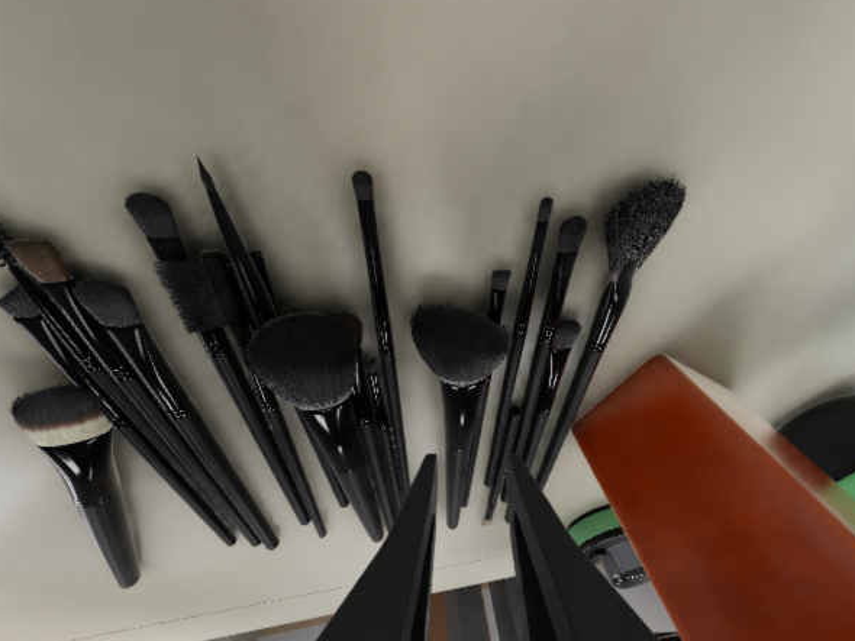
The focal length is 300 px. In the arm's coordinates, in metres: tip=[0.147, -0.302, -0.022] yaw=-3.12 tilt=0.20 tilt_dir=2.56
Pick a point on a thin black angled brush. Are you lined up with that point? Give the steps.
Thin black angled brush: at (10, 303)
Where the gripper would land: (458, 400)
Gap right in the image ≈ -0.121 m
Gap up in the image ≈ 0.052 m
Image right, in the arm's axes = (cos(yaw), sin(yaw)) = (cos(-3.12), sin(-3.12)) = (-1.000, -0.022)
Image up, in the arm's axes = (-sin(yaw), cos(yaw)) = (0.022, -1.000)
Move = gap right × image right + gap up × image up = -0.121 × (-1.000, -0.022) + 0.052 × (0.022, -1.000) = (0.122, -0.049) m
New position = tip + move = (0.147, -0.302) + (0.122, -0.049) = (0.269, -0.351) m
Length of the move = √(0.122² + (-0.049)²) = 0.131 m
Lined up (within 0.02 m)? 0.131 ≥ 0.02, so no
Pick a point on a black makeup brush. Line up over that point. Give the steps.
Black makeup brush: at (568, 237)
Where the gripper would land: (458, 400)
Gap right in the image ≈ 0.037 m
Gap up in the image ≈ 0.061 m
Image right, in the arm's axes = (cos(yaw), sin(yaw)) = (cos(-3.12), sin(-3.12)) = (-1.000, -0.022)
Image up, in the arm's axes = (-sin(yaw), cos(yaw)) = (0.022, -1.000)
Move = gap right × image right + gap up × image up = 0.037 × (-1.000, -0.022) + 0.061 × (0.022, -1.000) = (-0.036, -0.062) m
New position = tip + move = (0.147, -0.302) + (-0.036, -0.062) = (0.111, -0.364) m
Length of the move = √((-0.036)² + (-0.062)²) = 0.072 m
Already lined up (within 0.02 m)? 0.072 ≥ 0.02, so no
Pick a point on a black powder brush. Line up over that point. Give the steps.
Black powder brush: at (306, 344)
Where the gripper would land: (458, 400)
Gap right in the image ≈ -0.046 m
Gap up in the image ≈ 0.038 m
Image right, in the arm's axes = (cos(yaw), sin(yaw)) = (cos(-3.12), sin(-3.12)) = (-1.000, -0.022)
Image up, in the arm's axes = (-sin(yaw), cos(yaw)) = (0.022, -1.000)
Move = gap right × image right + gap up × image up = -0.046 × (-1.000, -0.022) + 0.038 × (0.022, -1.000) = (0.047, -0.037) m
New position = tip + move = (0.147, -0.302) + (0.047, -0.037) = (0.194, -0.339) m
Length of the move = √(0.047² + (-0.037)²) = 0.060 m
Already lined up (within 0.02 m)? 0.060 ≥ 0.02, so no
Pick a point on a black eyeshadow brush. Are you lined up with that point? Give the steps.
Black eyeshadow brush: at (241, 398)
Where the gripper would land: (458, 400)
Gap right in the image ≈ -0.080 m
Gap up in the image ≈ 0.008 m
Image right, in the arm's axes = (cos(yaw), sin(yaw)) = (cos(-3.12), sin(-3.12)) = (-1.000, -0.022)
Image up, in the arm's axes = (-sin(yaw), cos(yaw)) = (0.022, -1.000)
Move = gap right × image right + gap up × image up = -0.080 × (-1.000, -0.022) + 0.008 × (0.022, -1.000) = (0.080, -0.006) m
New position = tip + move = (0.147, -0.302) + (0.080, -0.006) = (0.227, -0.308) m
Length of the move = √(0.080² + (-0.006)²) = 0.080 m
Lined up (within 0.02 m)? 0.080 ≥ 0.02, so no
